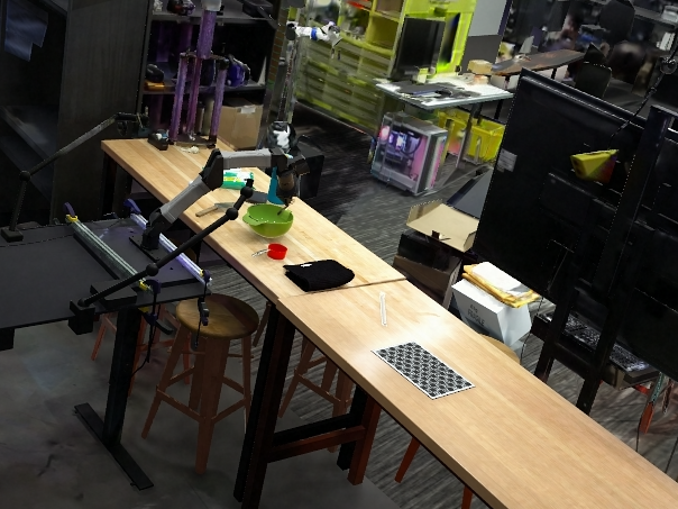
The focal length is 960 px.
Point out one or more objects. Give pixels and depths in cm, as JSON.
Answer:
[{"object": "black folded cloth", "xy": [317, 278], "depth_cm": 350.0}, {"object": "purple stand", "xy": [203, 42], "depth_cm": 432.3}, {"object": "calibration board", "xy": [443, 378], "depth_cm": 312.3}, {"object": "stool", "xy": [216, 347], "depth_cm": 376.8}, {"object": "green bowl", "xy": [280, 226], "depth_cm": 376.8}]

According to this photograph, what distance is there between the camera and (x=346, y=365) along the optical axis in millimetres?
3104

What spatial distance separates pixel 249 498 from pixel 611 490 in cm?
149.9

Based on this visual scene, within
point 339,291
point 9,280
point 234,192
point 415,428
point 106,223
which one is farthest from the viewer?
point 234,192

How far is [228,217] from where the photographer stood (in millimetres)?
3015

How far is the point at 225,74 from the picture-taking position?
4472mm

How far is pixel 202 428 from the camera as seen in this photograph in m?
3.870

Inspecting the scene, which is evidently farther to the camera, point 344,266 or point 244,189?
point 344,266

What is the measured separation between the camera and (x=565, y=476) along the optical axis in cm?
276.4

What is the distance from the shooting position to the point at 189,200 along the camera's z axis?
354.2 cm

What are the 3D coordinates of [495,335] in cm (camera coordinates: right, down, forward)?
(79.8, 41.2, 492.2)

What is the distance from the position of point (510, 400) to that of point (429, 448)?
1.330ft

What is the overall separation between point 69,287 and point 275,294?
71.2 cm

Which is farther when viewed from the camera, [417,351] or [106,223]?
[106,223]

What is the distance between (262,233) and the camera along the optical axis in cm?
378.2

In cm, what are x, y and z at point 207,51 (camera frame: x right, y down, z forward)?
(-59.5, -91.6, 434.5)

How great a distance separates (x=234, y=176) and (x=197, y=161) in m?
0.296

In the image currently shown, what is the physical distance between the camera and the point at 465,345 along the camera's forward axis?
3362 mm
